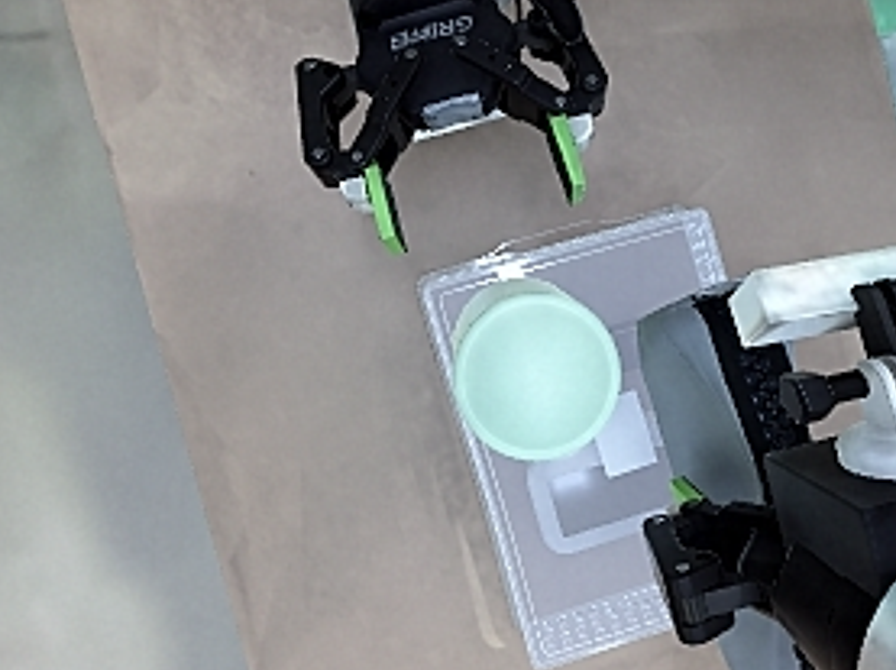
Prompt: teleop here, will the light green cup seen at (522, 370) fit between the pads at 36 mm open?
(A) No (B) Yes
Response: A

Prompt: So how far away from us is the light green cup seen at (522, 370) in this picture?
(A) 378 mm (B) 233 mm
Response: B

